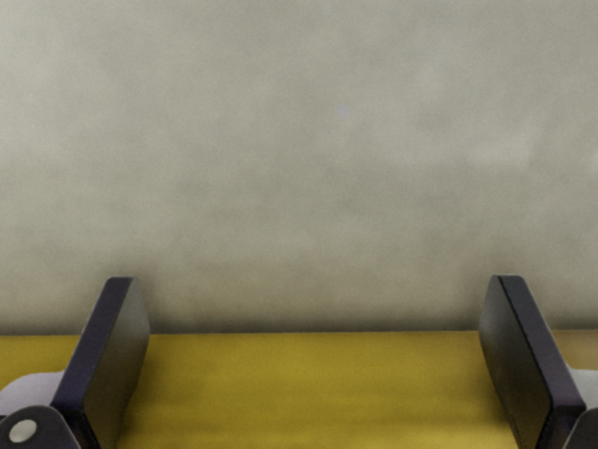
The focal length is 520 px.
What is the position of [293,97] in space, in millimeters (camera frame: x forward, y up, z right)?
(130, 32, -1)

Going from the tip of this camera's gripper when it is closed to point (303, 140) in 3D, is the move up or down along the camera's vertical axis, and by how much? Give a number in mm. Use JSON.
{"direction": "up", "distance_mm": 34}

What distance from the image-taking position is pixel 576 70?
131 mm

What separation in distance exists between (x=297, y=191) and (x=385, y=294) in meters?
0.041

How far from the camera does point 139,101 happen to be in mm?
128

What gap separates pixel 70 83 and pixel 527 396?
0.405 feet

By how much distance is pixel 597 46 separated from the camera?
0.129 m

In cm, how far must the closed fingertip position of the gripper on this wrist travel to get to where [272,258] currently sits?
1.3

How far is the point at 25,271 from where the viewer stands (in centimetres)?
14.3

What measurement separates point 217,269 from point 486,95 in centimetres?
8.5

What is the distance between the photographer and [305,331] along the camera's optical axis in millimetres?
156

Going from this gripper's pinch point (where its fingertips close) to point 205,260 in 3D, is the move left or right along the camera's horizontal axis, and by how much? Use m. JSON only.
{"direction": "left", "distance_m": 0.030}

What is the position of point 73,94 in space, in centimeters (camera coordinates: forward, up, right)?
(12.6, 3.1, -5.4)

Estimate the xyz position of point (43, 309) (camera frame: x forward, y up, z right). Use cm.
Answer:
(14.8, -2.4, -7.2)

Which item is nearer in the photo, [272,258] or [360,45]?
[360,45]

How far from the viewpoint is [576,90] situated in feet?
0.436

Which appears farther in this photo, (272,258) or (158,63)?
(272,258)

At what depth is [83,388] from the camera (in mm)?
98

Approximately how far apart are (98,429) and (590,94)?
139 millimetres

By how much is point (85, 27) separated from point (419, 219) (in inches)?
3.79

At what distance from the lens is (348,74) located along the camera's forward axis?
12.8 cm

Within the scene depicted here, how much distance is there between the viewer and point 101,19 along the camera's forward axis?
12.0 cm

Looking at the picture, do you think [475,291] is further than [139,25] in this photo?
Yes

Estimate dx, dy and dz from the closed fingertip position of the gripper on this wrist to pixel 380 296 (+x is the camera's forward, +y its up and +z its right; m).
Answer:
(0.010, -0.008, 0.020)
